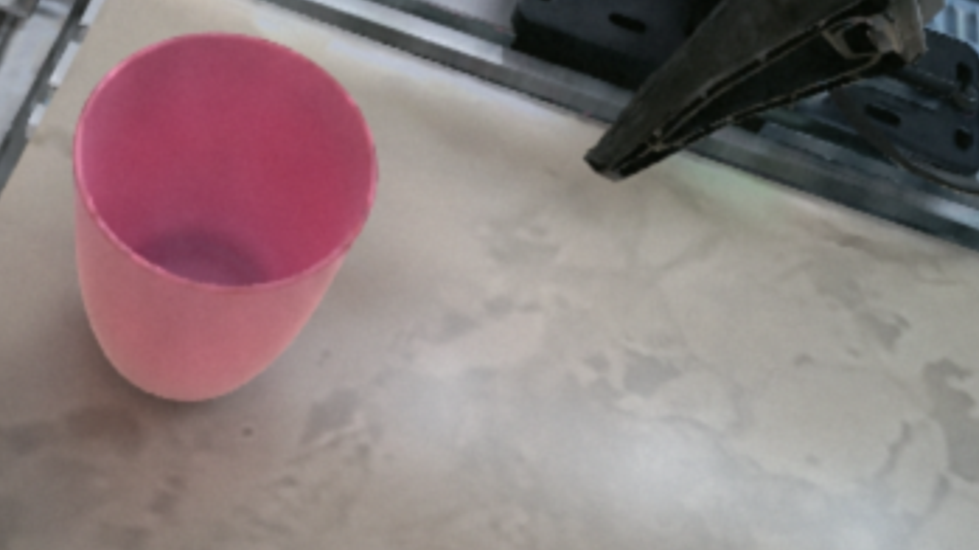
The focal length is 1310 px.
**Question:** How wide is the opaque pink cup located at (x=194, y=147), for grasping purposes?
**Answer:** ~3 in

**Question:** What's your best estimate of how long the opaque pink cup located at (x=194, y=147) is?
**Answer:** ~4 in

